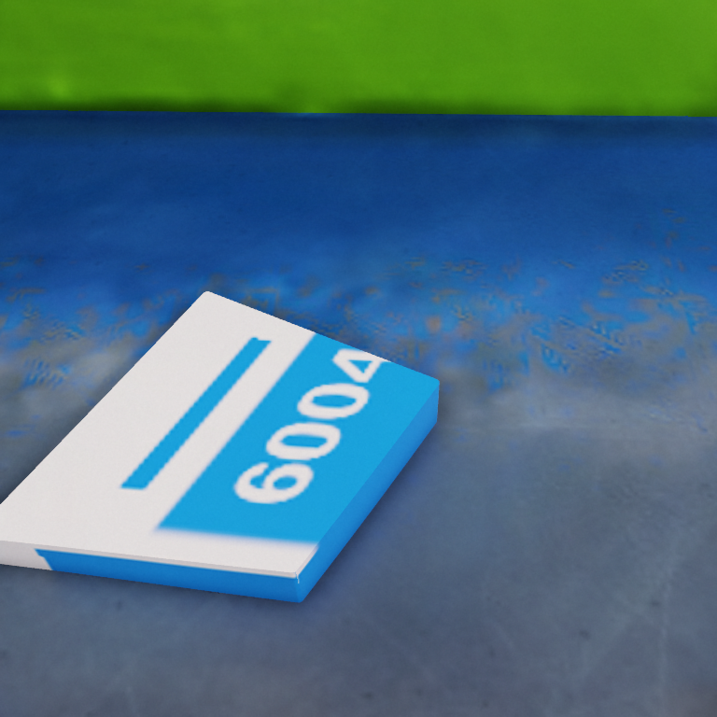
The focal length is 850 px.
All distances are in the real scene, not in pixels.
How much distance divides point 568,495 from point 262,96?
15.2 centimetres

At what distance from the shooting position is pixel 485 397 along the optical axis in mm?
184

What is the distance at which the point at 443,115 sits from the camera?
254 mm

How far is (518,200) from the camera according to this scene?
0.227m

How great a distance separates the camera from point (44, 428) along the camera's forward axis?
0.181 meters

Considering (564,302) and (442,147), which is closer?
(564,302)

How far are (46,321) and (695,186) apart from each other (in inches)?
6.78

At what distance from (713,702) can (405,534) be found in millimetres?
59

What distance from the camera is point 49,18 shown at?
23.7 centimetres

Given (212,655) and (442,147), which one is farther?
(442,147)

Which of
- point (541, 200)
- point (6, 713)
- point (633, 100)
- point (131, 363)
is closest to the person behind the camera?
point (6, 713)

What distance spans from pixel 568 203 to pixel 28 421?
0.145 meters

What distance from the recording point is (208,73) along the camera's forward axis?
0.812 ft

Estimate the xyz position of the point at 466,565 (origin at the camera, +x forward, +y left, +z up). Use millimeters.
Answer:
(158, -20, -39)

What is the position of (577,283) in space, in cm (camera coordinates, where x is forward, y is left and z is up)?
(20.6, -5.3, 1.8)

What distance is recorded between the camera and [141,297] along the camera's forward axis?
0.206m

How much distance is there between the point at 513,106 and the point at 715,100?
2.29 inches

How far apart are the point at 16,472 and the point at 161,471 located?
0.036 m

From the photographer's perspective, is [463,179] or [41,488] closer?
[41,488]

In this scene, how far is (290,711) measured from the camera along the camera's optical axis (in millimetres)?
142

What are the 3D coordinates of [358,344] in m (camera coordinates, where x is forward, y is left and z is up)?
(0.195, 0.000, 0.003)

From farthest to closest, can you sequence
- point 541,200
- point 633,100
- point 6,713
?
point 633,100 → point 541,200 → point 6,713

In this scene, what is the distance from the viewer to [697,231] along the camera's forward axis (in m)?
0.217
